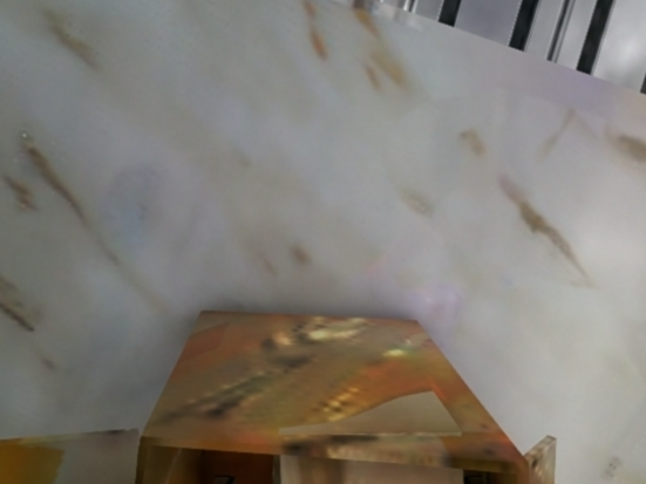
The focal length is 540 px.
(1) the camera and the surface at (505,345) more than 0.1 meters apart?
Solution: yes
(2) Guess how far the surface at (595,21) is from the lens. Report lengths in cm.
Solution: Close to 28.9 centimeters.
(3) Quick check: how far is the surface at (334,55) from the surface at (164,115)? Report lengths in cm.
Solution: It comes to 8.8 centimeters.
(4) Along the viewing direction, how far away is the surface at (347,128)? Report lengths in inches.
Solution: Approximately 10.8 inches.
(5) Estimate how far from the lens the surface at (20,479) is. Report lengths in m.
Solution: Roughly 0.141 meters.
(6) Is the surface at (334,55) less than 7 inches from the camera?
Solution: no
